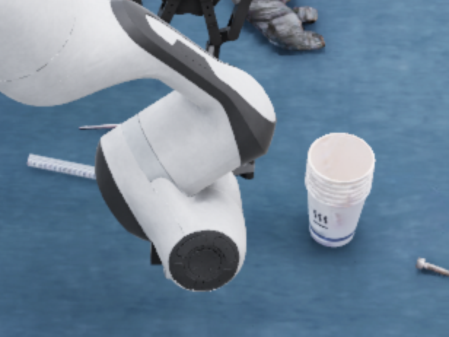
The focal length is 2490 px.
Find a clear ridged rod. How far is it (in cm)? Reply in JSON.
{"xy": [60, 165], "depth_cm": 286.4}
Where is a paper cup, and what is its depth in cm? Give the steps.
Pixel: (346, 167)
Opposite edges: (307, 159), (374, 159)
Size in the image = 374 - 307 = 67 px
True size ≈ 7.4 cm
Distance from the camera = focal length · true size / size in the image = 2490 · 7.4 / 67 = 275.0 cm
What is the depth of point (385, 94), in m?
3.01
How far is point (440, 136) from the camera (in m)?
2.97
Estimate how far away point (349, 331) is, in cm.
275.3
